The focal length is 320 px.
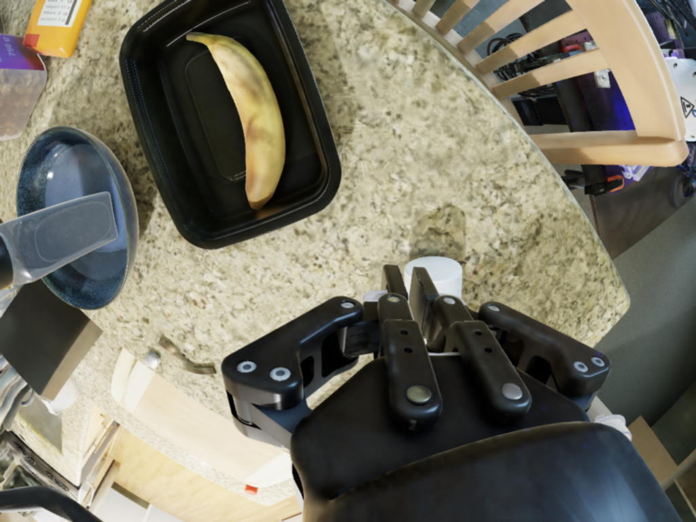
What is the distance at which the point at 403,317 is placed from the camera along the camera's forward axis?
0.109 metres

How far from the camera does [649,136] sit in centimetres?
20.5

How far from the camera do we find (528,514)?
2.4 centimetres

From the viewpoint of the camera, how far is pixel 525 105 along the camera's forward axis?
0.657 meters

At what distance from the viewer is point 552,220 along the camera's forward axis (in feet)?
0.895

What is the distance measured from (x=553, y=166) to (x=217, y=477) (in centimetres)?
163.8

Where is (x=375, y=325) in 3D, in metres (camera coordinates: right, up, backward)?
(0.010, -0.024, -0.118)

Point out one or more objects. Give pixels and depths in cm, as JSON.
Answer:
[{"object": "orange snack package", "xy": [58, 45], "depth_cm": 18.5}, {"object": "translucent bottle", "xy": [91, 223], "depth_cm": 23.5}, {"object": "ripe banana", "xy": [255, 109], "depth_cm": 21.5}]

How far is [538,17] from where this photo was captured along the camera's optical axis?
0.363 meters

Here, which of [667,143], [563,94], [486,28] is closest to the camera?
[667,143]

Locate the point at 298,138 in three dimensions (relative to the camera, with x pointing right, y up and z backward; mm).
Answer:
(-41, 102, -252)

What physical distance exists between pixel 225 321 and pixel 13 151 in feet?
1.298

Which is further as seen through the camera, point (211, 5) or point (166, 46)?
point (166, 46)

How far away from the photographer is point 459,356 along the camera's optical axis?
0.306 feet

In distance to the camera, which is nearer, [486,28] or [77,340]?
[486,28]

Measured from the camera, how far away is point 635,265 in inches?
51.09

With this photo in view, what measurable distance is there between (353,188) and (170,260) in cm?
20.1

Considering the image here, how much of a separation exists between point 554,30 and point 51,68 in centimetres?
57.1
